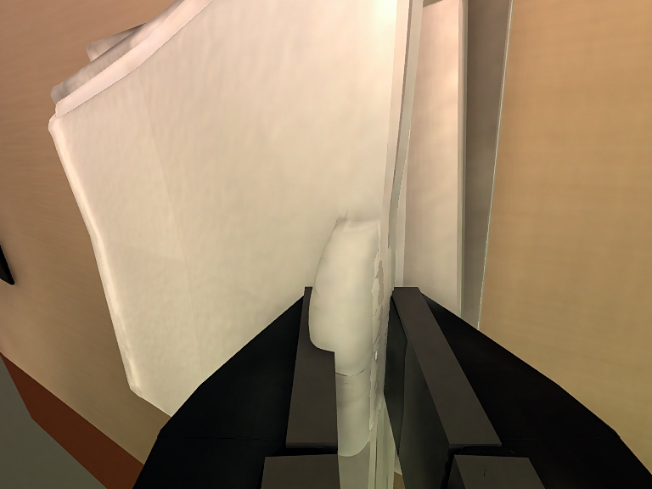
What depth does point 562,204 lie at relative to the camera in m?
0.11

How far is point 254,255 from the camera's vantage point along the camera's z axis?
0.08 m

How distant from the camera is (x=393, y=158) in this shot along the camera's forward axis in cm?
5.2

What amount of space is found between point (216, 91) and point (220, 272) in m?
0.05

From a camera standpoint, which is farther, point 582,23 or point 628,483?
point 582,23

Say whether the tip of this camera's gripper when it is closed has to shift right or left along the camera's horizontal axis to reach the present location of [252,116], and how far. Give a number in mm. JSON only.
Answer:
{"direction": "left", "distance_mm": 23}

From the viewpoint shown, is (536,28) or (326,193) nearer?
(326,193)

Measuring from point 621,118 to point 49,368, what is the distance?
768mm

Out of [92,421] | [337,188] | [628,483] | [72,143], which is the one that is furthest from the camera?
[92,421]

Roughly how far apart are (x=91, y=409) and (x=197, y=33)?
63.3 cm

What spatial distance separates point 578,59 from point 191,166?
0.12 metres

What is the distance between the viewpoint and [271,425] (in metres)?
0.04

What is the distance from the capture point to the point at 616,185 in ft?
0.34

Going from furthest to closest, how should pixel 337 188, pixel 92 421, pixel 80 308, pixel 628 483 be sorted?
1. pixel 92 421
2. pixel 80 308
3. pixel 337 188
4. pixel 628 483

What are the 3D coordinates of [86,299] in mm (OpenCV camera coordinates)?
(-272, 62, 363)

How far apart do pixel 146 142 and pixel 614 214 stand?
0.15 metres

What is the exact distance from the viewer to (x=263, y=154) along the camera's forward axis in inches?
2.64

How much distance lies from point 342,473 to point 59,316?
1.653 feet

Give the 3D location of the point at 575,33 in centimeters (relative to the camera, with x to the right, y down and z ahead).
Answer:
(7.5, -6.4, 9.7)

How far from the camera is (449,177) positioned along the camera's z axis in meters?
0.07

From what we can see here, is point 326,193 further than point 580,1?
No

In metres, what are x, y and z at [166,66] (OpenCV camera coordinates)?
(-0.040, -0.045, 0.080)

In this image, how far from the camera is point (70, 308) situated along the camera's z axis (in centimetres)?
39.9

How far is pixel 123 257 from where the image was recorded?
0.14 metres

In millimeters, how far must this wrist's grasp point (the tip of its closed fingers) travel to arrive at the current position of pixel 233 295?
43

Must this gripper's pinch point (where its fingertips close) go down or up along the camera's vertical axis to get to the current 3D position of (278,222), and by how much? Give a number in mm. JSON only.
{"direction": "up", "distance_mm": 27}

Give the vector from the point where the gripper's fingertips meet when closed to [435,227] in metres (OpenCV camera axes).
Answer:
(0.019, -0.026, 0.003)
